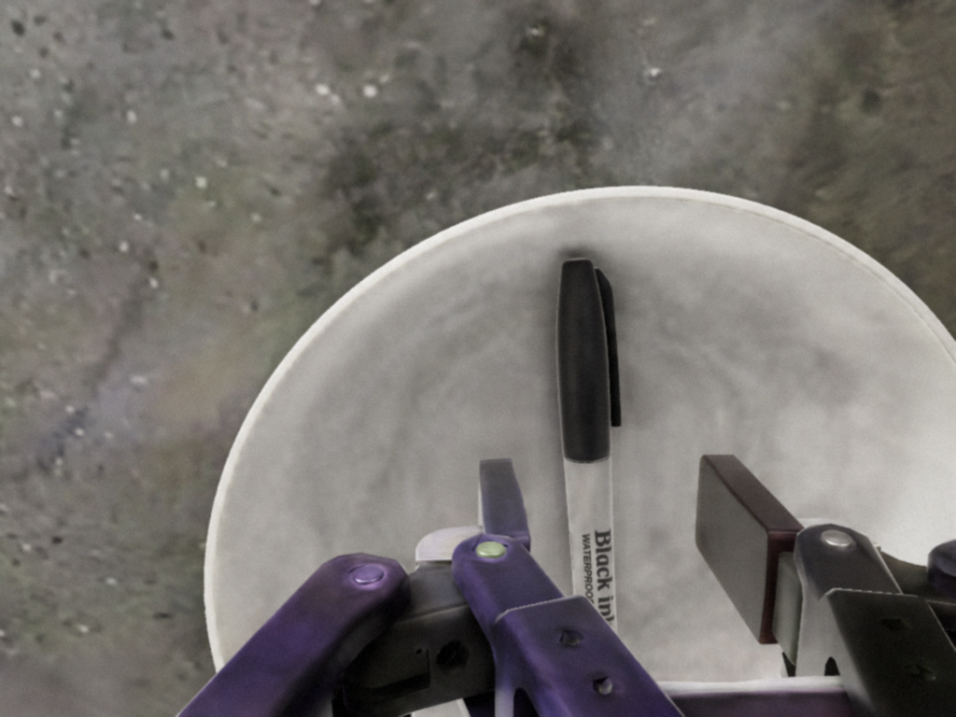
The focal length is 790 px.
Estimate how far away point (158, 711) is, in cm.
24.2
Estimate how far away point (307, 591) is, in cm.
11.0
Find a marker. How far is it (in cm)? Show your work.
Pixel: (589, 525)
Edge pixels: (570, 545), (613, 543)
Apparent size = √((613 - 570)² + (545 - 543)²) = 43 px
True size ≈ 1.1 cm
Depth = focal length · true size / apparent size = 790 · 1.1 / 43 = 20.2 cm
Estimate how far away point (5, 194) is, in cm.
20.3
